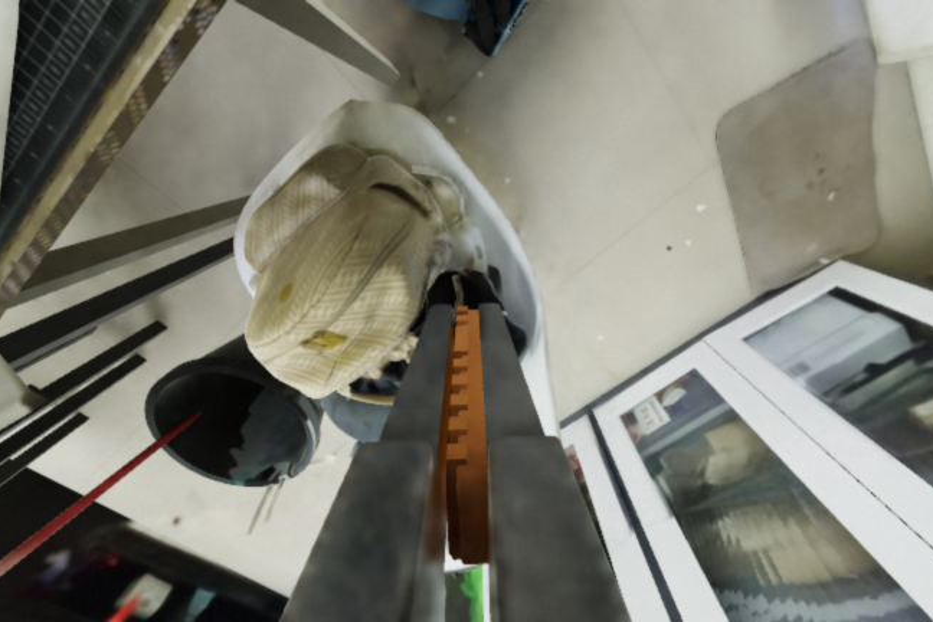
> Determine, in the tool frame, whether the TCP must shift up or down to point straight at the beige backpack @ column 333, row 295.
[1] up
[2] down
[2]
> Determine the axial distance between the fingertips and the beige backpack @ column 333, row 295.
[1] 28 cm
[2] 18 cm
[1]
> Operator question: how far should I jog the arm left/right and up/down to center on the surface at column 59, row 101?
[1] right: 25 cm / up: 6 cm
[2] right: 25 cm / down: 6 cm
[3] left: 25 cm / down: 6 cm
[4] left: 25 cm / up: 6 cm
[4]
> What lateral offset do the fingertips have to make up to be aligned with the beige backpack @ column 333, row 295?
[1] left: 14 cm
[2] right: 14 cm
[1]
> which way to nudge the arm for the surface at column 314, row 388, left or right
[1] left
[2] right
[1]
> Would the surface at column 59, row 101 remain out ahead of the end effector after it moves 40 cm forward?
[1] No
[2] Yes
[1]
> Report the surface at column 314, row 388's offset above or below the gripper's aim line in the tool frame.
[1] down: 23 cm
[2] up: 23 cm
[1]
